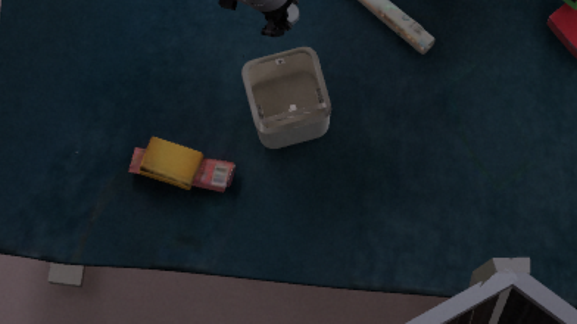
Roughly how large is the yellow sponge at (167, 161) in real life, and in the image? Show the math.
Actual size ≈ 10.1 cm
Edges: (144, 154), (197, 171)
Apparent size = √((197 - 144)² + (171 - 154)²) = 56 px
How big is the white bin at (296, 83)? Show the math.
Actual size ≈ 14.0 cm
Edges: (250, 108), (326, 87)
Apparent size = √((326 - 250)² + (108 - 87)²) = 79 px
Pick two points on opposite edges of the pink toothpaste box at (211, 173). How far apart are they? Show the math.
Actual size ≈ 6.5 cm
Edges: (197, 170), (232, 178)
Apparent size = √((232 - 197)² + (178 - 170)²) = 36 px
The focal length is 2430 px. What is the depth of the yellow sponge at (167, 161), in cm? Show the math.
Depth = focal length × actual size / apparent size = 2430 × 10.1 / 56 = 438.3 cm
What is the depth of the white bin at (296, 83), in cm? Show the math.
Depth = focal length × actual size / apparent size = 2430 × 14.0 / 79 = 430.6 cm
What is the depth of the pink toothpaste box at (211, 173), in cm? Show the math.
Depth = focal length × actual size / apparent size = 2430 × 6.5 / 36 = 438.8 cm
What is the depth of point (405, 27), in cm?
448.2
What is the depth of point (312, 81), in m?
4.496
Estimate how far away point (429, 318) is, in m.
3.337
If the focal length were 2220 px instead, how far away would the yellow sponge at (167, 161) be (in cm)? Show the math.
Depth = focal length × actual size / apparent size = 2220 × 10.1 / 56 = 400.4 cm
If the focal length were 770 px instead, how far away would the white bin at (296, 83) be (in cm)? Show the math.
Depth = focal length × actual size / apparent size = 770 × 14.0 / 79 = 136.5 cm
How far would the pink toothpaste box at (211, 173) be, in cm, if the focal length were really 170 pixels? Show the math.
Depth = focal length × actual size / apparent size = 170 × 6.5 / 36 = 30.7 cm
